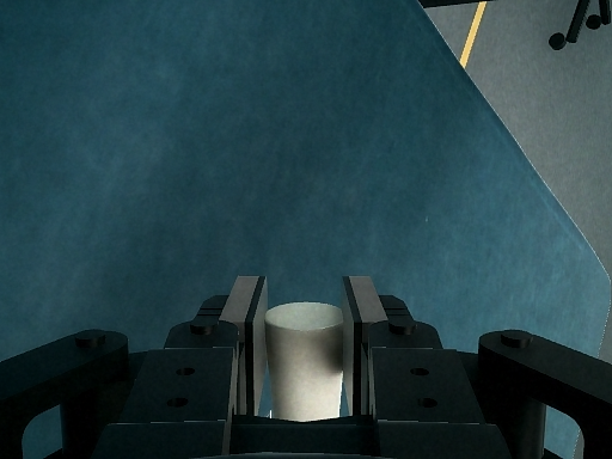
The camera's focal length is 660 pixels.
Query: Report the depth value at the point at x=328, y=268. Measure in cm. Digits only.
Result: 39.4
Query: Guess how far the point at x=110, y=379 is from the lens. Measure in cm. Digits only.
Result: 10.8
Query: For this image, determine the depth of the point at x=434, y=124. Measure in cm. Digits only.
Result: 46.3
